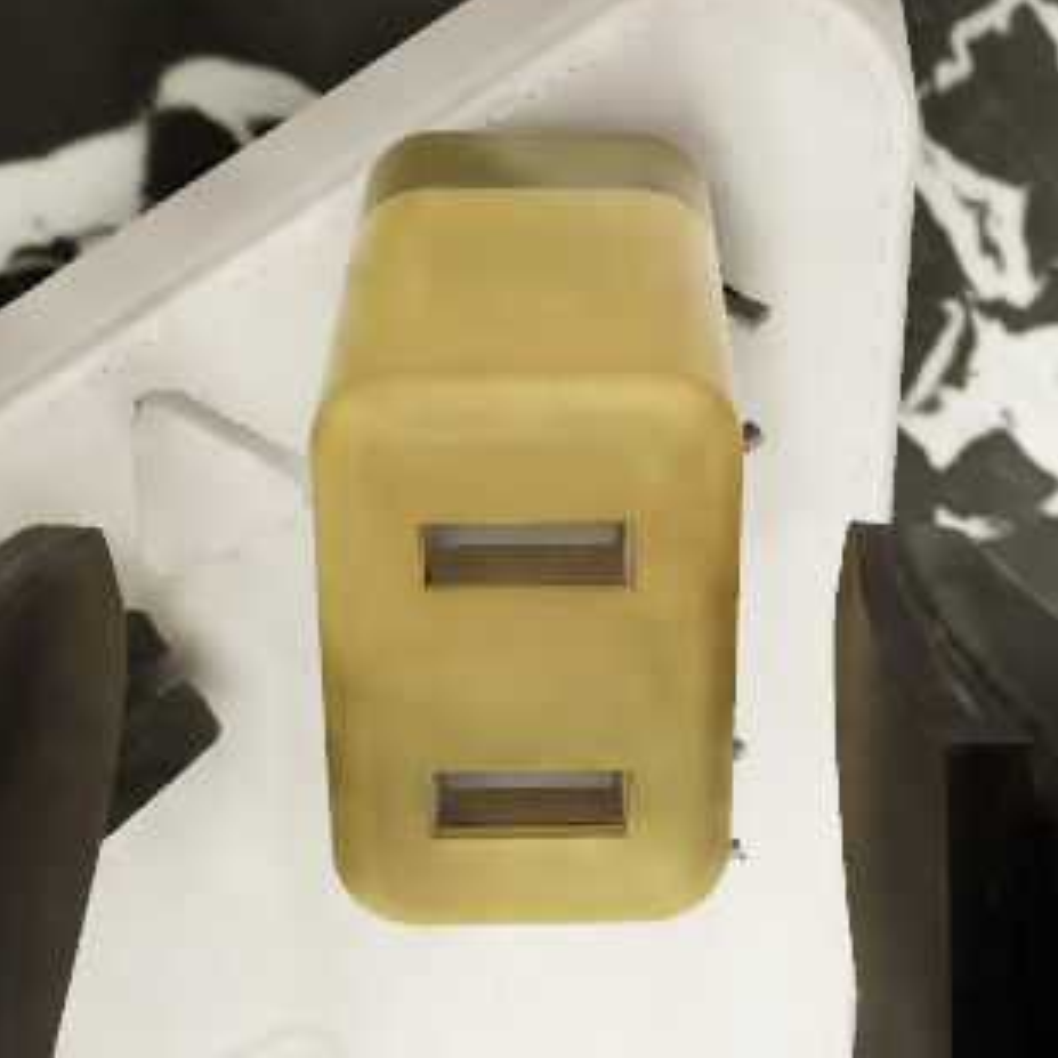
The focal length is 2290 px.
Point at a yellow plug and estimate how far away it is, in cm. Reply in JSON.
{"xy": [580, 422], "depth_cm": 13.5}
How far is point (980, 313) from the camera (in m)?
0.214
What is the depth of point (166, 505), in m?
0.186
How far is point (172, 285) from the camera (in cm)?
18.3
